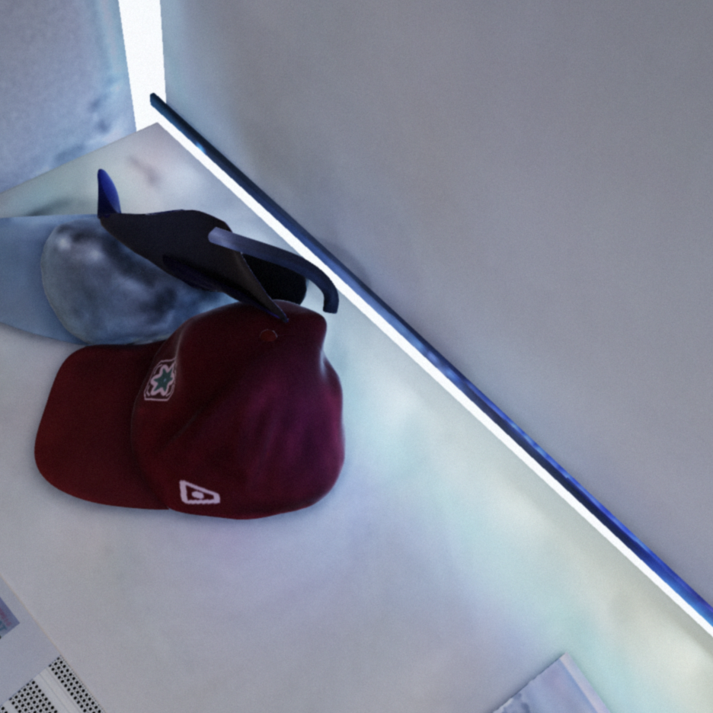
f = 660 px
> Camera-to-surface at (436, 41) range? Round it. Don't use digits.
Forty-five centimetres.
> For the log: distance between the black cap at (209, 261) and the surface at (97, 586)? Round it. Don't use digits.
Twenty-nine centimetres.
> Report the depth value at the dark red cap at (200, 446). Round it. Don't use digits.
Fifty-three centimetres.
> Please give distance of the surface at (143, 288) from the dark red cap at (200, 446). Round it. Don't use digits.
Seventeen centimetres.
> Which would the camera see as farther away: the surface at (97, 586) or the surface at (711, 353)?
The surface at (97, 586).
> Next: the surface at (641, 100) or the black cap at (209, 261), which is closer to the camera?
The surface at (641, 100).
